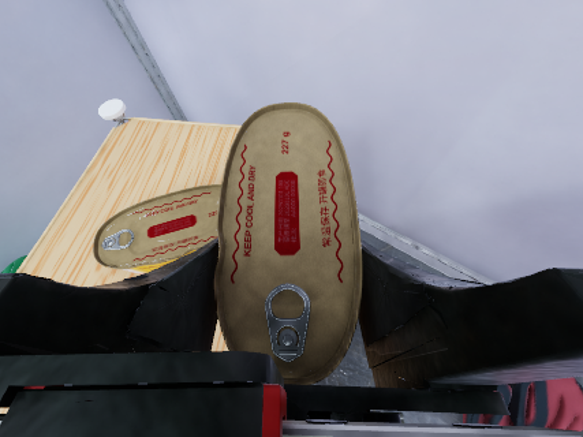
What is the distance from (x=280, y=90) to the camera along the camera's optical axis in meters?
0.45

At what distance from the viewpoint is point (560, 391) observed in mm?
411

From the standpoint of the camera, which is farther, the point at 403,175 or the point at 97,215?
the point at 403,175

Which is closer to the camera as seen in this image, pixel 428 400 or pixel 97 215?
pixel 428 400

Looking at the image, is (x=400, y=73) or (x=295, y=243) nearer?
(x=295, y=243)

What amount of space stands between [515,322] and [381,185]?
48.6 centimetres

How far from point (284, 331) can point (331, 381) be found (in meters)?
0.44

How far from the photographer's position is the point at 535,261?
16.90 inches

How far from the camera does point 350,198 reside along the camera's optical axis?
4.97 inches

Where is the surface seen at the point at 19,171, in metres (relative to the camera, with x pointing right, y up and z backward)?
(-0.612, 0.106, -0.502)

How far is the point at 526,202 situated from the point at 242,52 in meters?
0.52

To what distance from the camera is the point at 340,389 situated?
66 millimetres

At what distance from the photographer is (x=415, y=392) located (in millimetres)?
66

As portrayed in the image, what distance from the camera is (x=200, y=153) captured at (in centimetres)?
31.3

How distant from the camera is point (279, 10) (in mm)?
329

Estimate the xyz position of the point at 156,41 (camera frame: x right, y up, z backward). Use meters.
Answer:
(-0.320, 0.417, -0.539)

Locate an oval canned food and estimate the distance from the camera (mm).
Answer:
[275,249], 118 mm

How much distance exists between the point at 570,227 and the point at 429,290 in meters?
0.46
